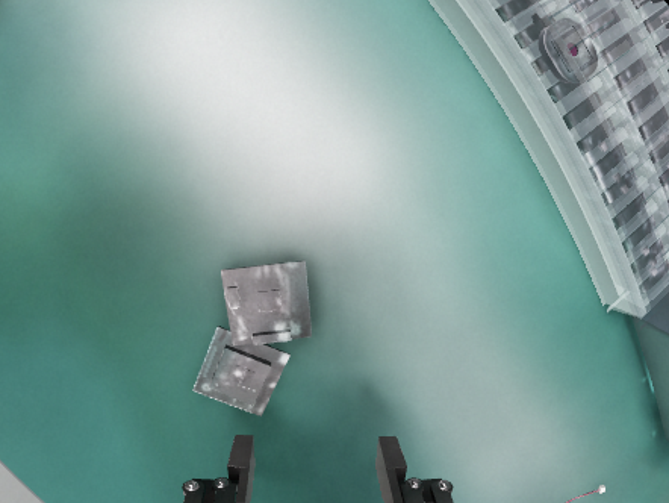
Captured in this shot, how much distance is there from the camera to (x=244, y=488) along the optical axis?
0.141 meters

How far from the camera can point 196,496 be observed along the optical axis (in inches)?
5.29

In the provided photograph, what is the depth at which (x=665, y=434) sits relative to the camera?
0.273m

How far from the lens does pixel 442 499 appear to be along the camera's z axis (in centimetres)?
13.9

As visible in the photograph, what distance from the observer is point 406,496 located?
0.463 feet

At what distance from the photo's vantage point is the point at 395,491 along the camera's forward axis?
0.144 m

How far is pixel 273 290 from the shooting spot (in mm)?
213
